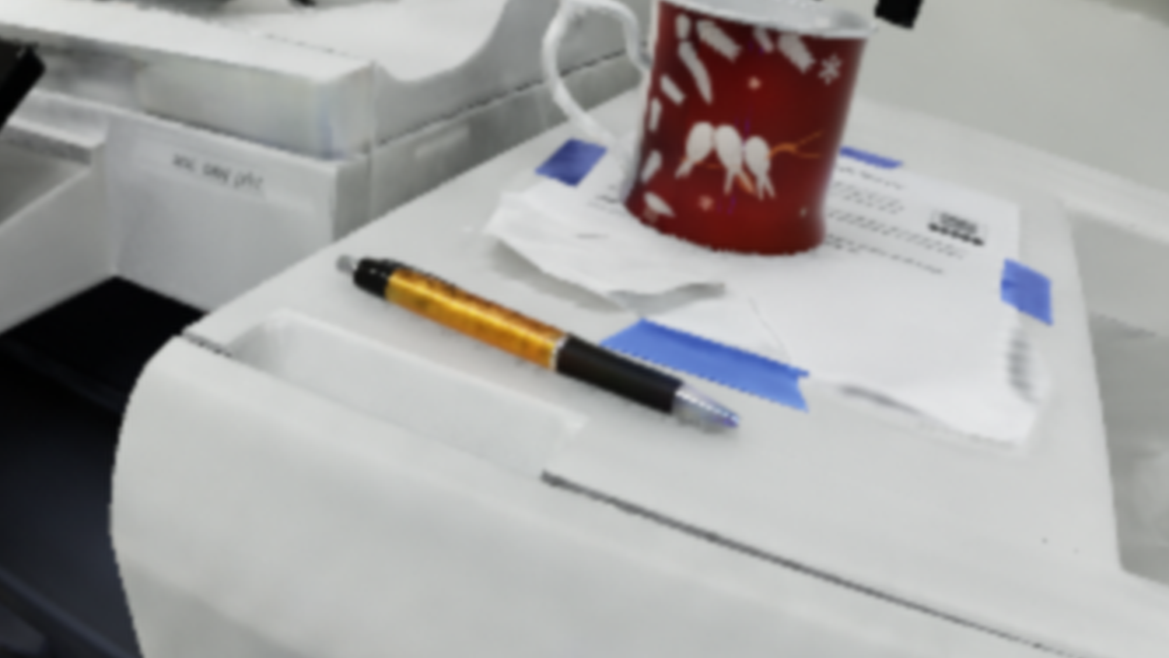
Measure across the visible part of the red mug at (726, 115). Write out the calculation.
Physical size: about 12.0 cm
Endpoints: (542, 71), (843, 144)
Apparent size = sqrt((843 - 542)^2 + (144 - 71)^2) = 310 px
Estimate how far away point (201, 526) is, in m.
0.24
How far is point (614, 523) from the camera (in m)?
0.23
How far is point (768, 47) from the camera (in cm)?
32.4
